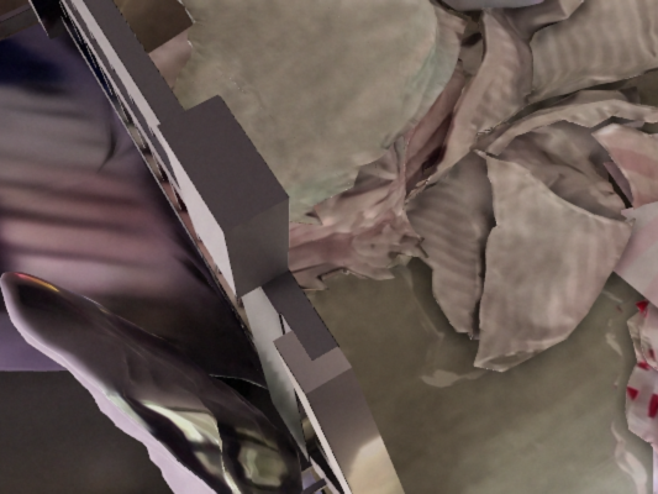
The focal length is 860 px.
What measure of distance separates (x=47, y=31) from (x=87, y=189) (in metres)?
0.104

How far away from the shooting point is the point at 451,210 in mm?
613

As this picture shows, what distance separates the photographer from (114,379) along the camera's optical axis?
1.009ft

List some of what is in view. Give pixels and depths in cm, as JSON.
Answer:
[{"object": "narrow folded cloth", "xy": [503, 87], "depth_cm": 62.0}, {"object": "crumpled beige cloth", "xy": [525, 229], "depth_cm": 59.5}]

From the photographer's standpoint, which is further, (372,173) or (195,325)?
(372,173)

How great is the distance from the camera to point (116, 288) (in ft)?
1.363

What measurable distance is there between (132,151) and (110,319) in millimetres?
110

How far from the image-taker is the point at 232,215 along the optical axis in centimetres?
18.9

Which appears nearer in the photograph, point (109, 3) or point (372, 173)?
point (109, 3)

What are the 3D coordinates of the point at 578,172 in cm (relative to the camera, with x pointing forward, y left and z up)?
(62.3, -18.0, 5.4)

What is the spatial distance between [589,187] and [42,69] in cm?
37.5

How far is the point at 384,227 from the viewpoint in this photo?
56.9cm

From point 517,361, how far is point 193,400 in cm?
27.9

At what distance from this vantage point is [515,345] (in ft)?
1.829

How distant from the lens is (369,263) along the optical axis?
1.860 feet

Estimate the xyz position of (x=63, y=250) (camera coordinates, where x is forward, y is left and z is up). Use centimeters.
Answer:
(42.2, 13.0, -0.2)

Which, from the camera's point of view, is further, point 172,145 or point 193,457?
point 193,457

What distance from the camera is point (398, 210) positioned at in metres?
0.568
